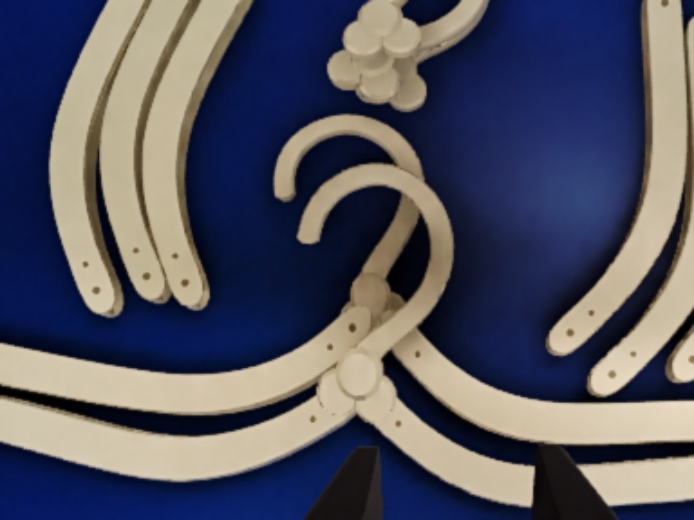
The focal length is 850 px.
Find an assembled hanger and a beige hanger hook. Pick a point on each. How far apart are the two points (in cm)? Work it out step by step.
Assembled hanger: pixel (360, 381), depth ≈ 24.4 cm
Beige hanger hook: pixel (371, 24), depth ≈ 25.8 cm
Difference across the image ≈ 10.7 cm
Depth difference = 25.8 - 24.4 = 1.4 cm
Distance = √(difference across the image² + depth difference²) = √(10.7² + 1.4²) = 10.8 cm
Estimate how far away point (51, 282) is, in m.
0.26
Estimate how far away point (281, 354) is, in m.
0.26
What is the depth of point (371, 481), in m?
0.10
